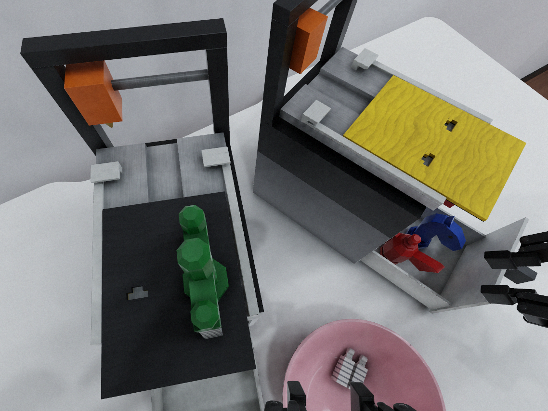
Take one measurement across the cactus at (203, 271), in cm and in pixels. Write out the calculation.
Actual span ≈ 6.8 cm
Edges: (188, 205), (216, 329)
Apparent span = √((216 − 188)² + (329 − 205)²) = 127 px
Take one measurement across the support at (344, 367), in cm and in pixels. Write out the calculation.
Actual span ≈ 4.0 cm
Edges: (338, 382), (353, 349)
Apparent span = √((353 − 338)² + (382 − 349)²) = 36 px
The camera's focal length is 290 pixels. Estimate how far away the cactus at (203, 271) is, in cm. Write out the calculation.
Distance = focal length × actual span ÷ apparent span = 290 × 6.8 ÷ 127 = 15.5 cm
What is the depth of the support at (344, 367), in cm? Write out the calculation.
Distance = focal length × actual span ÷ apparent span = 290 × 4.0 ÷ 36 = 32.2 cm
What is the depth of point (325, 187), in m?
0.30
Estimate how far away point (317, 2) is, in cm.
42.2
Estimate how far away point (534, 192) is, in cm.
43.4
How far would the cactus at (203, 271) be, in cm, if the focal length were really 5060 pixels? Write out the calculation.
Distance = focal length × actual span ÷ apparent span = 5060 × 6.8 ÷ 127 = 270.9 cm
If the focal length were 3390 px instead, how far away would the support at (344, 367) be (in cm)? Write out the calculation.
Distance = focal length × actual span ÷ apparent span = 3390 × 4.0 ÷ 36 = 376.7 cm
